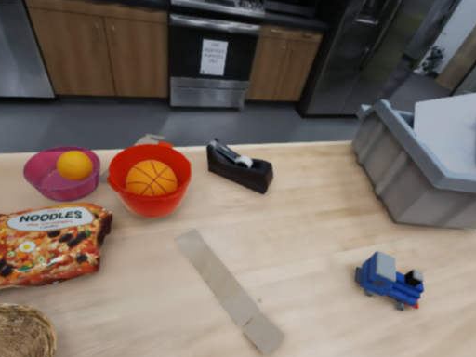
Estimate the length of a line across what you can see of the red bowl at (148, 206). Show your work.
True span ≈ 14.4 cm
Endpoints: (123, 149), (179, 205)
Apparent span = √((179 - 123)² + (205 - 149)²) = 79 px
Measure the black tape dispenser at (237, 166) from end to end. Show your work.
True span ≈ 15.7 cm
Endpoints: (206, 152), (272, 182)
Apparent span = √((272 - 206)² + (182 - 152)²) = 72 px
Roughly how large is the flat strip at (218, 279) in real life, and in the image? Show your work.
True span ≈ 23.7 cm
Endpoints: (181, 235), (275, 347)
Apparent span = √((275 - 181)² + (347 - 235)²) = 146 px
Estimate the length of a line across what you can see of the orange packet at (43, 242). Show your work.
True span ≈ 12.0 cm
Endpoints: (40, 208), (48, 285)
Apparent span = √((48 - 40)² + (285 - 208)²) = 77 px
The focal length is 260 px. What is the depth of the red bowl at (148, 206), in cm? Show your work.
Distance from the camera = focal length × true span / apparent span = 260 × 14.4 / 79 = 47.4 cm
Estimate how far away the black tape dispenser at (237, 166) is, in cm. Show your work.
Distance from the camera = focal length × true span / apparent span = 260 × 15.7 / 72 = 56.7 cm
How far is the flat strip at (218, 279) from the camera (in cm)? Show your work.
Distance from the camera = focal length × true span / apparent span = 260 × 23.7 / 146 = 42.2 cm
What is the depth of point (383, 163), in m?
0.646
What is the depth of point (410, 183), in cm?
56.0
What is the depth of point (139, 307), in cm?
38.5
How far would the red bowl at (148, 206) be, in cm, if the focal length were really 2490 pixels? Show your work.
Distance from the camera = focal length × true span / apparent span = 2490 × 14.4 / 79 = 453.9 cm
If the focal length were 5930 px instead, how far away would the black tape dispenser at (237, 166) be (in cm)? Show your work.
Distance from the camera = focal length × true span / apparent span = 5930 × 15.7 / 72 = 1293.1 cm
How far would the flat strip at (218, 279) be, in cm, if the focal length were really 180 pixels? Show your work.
Distance from the camera = focal length × true span / apparent span = 180 × 23.7 / 146 = 29.2 cm
